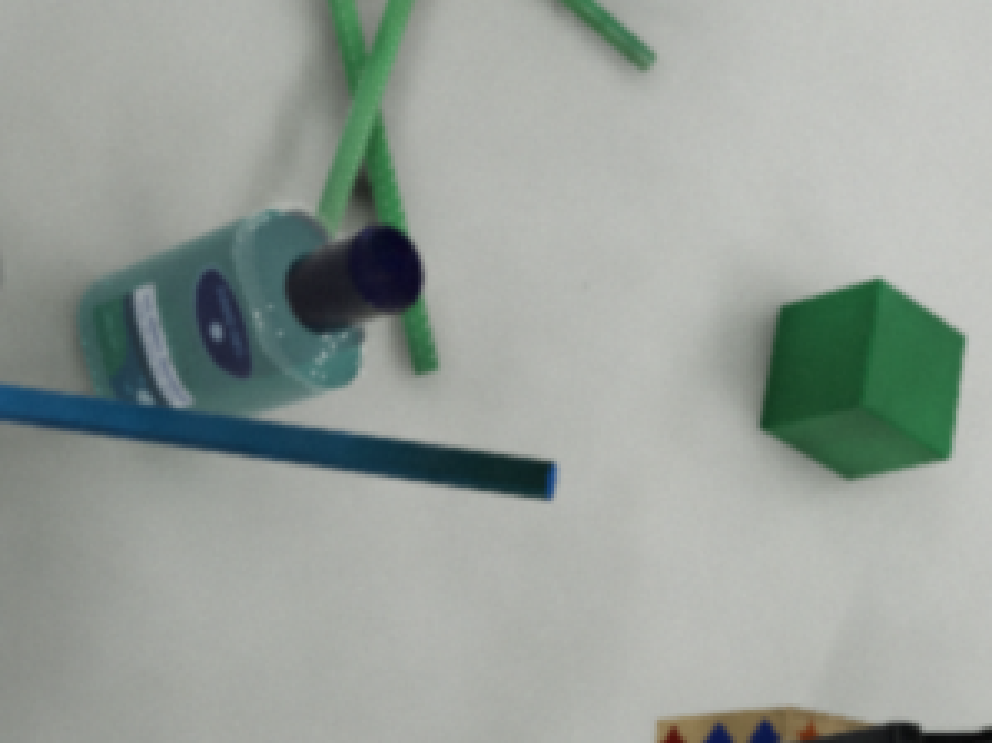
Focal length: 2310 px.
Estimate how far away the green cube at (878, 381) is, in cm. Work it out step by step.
Actual size ≈ 6.8 cm
Endpoints: (769, 366), (958, 393)
Size in pixels = √((958 − 769)² + (393 − 366)²) = 191 px
Depth = focal length × actual size / size in pixels = 2310 × 6.8 / 191 = 82.2 cm
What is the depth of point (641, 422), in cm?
77.7
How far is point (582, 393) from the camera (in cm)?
76.0
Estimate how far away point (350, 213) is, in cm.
70.6
